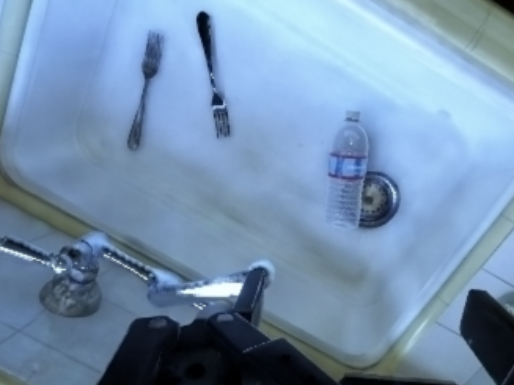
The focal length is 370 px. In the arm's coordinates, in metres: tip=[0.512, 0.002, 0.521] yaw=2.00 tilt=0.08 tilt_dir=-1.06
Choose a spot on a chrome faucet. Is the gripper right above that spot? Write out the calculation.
Chrome faucet: at (201, 294)
Where the gripper would land: (346, 160)
Error right in the image ≈ -0.141 m
Error up in the image ≈ -0.117 m
Image right, in the arm's axes = (cos(yaw), sin(yaw)) = (cos(2.00), sin(2.00)) = (-0.416, 0.909)
Image up, in the arm's axes = (-sin(yaw), cos(yaw)) = (-0.909, -0.416)
Move = error right * image right + error up * image up = -0.141 * (-0.416, 0.909) + (-0.117) * (-0.909, -0.416) = (0.165, -0.079) m
Goal = tip + move = (0.512, 0.002) + (0.165, -0.079) = (0.677, -0.077) m
Distance to move = sqrt(0.165^2 + (-0.079)^2) = 0.183 m
Lined up (within 0.02 m)? 0.183 >= 0.02, so no
